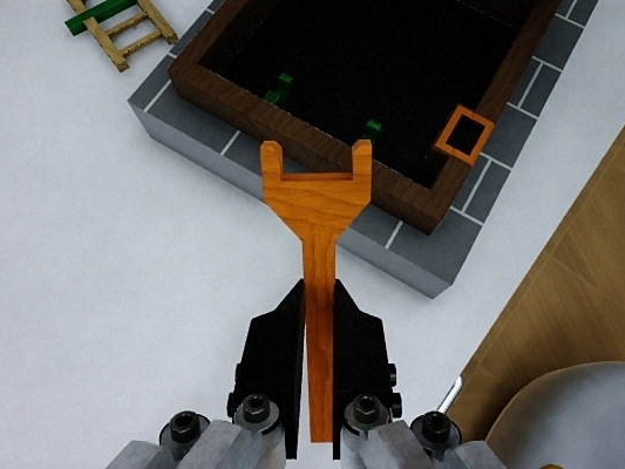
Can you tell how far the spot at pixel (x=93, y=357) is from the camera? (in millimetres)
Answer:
253 millimetres
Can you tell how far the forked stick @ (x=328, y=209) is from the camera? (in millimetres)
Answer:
138 millimetres
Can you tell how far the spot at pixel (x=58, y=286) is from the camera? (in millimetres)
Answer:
264 millimetres
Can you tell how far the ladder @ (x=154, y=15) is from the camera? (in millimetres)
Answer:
311 millimetres
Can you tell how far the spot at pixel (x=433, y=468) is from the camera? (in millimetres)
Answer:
72 millimetres
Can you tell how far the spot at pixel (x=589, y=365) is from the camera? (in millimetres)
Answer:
781 millimetres
